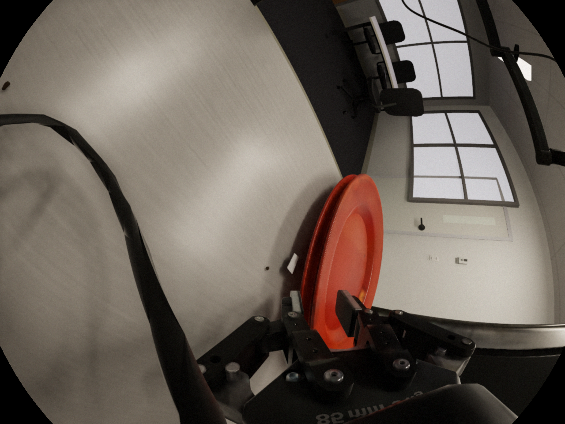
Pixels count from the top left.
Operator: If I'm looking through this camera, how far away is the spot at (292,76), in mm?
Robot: 180
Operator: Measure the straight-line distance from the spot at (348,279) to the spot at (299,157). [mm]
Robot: 175
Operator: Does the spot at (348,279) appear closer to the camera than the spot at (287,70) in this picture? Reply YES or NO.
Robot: NO
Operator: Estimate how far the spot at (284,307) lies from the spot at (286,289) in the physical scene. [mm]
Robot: 55
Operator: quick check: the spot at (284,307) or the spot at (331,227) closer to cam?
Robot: spot at (284,307)
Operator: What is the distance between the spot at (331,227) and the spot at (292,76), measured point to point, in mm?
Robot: 147
